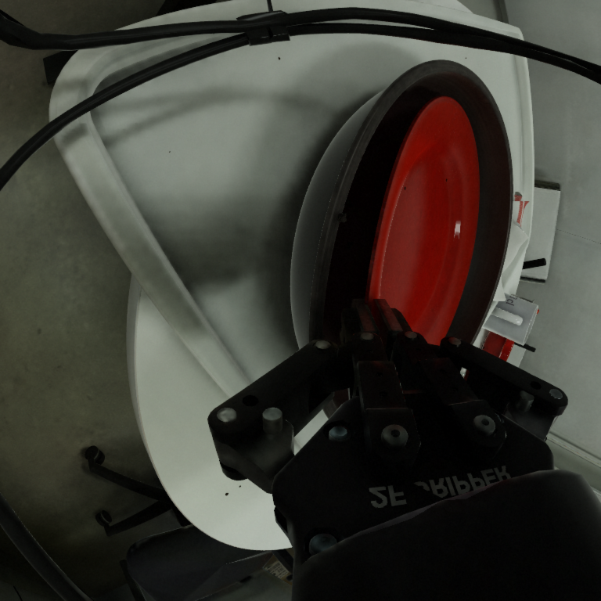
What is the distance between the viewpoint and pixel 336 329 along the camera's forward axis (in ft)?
0.78

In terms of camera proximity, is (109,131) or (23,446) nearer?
(109,131)

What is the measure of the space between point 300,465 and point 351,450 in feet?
0.05

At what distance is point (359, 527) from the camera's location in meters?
0.05

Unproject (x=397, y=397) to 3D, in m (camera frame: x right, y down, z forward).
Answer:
(0.028, 0.028, 0.083)

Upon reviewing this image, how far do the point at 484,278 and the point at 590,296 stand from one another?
1186mm

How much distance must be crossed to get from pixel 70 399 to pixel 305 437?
0.87 metres

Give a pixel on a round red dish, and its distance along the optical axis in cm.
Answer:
(433, 202), 24.4 cm

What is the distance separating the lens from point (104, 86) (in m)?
0.09

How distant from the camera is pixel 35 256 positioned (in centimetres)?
58.2

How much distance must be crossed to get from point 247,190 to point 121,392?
955 millimetres

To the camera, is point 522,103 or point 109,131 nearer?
point 109,131

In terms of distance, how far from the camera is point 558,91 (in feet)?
2.15

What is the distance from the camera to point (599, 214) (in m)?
0.76

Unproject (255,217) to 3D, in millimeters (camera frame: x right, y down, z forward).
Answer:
(-25, -46, 165)

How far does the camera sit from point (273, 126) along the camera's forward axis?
151mm

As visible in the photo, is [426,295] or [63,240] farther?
[63,240]

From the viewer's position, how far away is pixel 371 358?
0.11 metres
